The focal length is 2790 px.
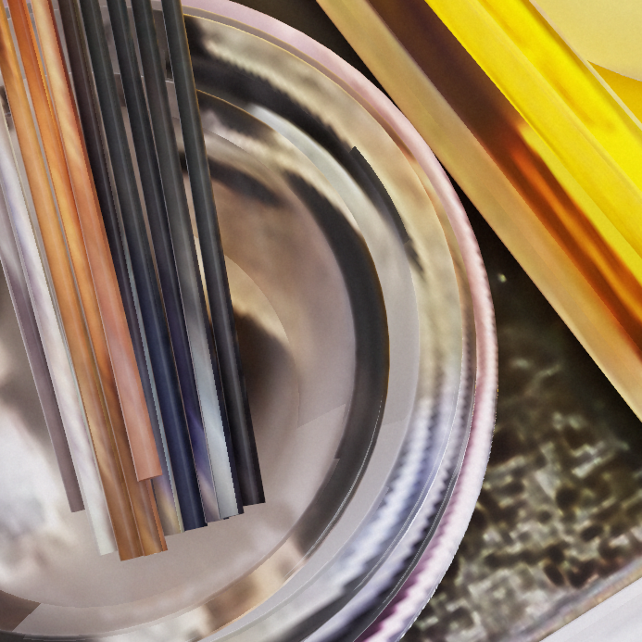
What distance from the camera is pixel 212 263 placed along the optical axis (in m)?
0.722

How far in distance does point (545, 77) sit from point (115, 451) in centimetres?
15.3

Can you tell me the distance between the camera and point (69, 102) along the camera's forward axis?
0.729 metres

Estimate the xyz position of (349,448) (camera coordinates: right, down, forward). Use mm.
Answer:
(7, 32, 691)

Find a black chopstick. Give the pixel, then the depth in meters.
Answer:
(159, 214), 0.726 meters

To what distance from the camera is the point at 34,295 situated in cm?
72.8

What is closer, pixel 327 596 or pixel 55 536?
pixel 327 596

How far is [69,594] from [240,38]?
15.2 cm

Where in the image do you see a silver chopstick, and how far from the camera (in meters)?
(74, 415), 0.727 meters

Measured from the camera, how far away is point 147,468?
0.718m

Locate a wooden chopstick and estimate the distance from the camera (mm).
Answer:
(89, 220), 725 mm

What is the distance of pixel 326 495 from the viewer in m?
0.687

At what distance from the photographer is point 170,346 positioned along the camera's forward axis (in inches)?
29.74

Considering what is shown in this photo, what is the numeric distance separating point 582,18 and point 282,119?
3.42 inches

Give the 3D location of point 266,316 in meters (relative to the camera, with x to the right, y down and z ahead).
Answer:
(-0.015, -0.001, 0.746)

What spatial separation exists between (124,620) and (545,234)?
16.3cm

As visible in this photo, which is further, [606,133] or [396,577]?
[396,577]

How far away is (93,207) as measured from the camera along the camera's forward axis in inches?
28.57

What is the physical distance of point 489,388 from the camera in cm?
73.4
